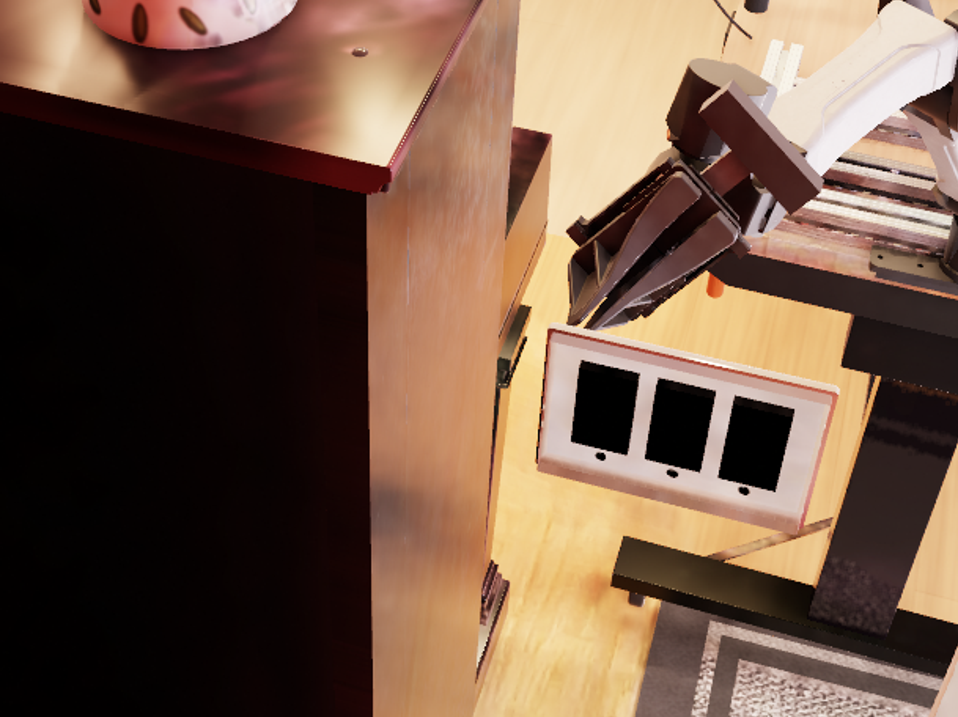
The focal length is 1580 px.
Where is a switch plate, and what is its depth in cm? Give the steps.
Pixel: (647, 406)
Opposite edges: (541, 398), (821, 461)
Size in the image = √((821 − 541)² + (461 − 398)²) = 287 px
True size ≈ 17.2 cm
Distance from the camera = focal length × true size / size in the image = 1580 × 17.2 / 287 = 94.7 cm
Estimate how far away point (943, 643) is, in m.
2.04
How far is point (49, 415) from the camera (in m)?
1.23
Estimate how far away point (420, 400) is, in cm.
124.8
